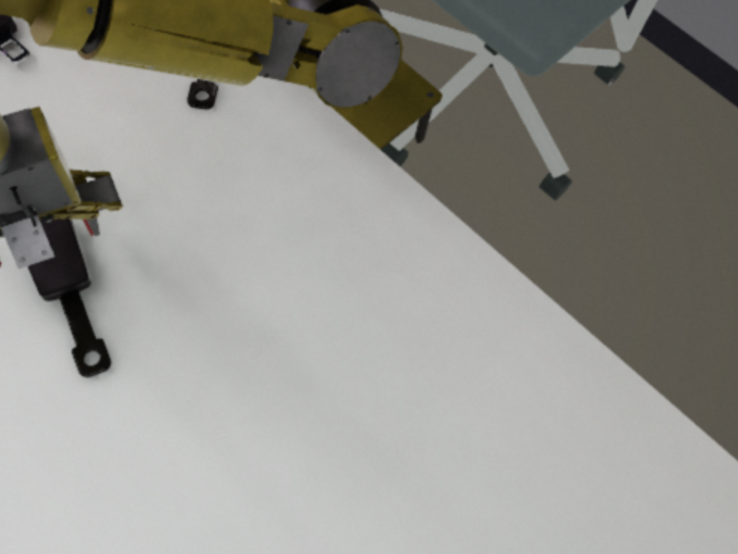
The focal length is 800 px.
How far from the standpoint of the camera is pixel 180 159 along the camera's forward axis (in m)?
0.821

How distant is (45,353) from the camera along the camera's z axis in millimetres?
724

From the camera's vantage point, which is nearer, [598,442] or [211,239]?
[598,442]

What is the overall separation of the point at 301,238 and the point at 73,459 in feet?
0.949

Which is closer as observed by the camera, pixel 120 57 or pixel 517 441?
pixel 120 57

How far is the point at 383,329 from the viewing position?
2.497 ft

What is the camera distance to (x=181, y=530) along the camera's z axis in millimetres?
670

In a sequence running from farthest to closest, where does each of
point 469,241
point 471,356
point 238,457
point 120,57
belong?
point 469,241
point 471,356
point 238,457
point 120,57

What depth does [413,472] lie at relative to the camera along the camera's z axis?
0.707 meters

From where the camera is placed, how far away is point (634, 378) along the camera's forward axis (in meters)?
0.761

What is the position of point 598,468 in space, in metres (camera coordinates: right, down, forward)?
(0.207, 0.172, 0.722)

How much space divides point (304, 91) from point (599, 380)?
431 mm

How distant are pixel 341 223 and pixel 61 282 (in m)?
0.269

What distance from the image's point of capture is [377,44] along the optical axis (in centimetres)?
57.3

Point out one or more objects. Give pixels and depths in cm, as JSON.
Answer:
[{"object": "black seat belt buckle", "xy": [61, 278], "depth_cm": 72.8}]

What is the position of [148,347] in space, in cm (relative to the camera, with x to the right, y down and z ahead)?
(-20.2, 6.4, 73.4)

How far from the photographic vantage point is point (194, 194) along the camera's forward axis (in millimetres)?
805
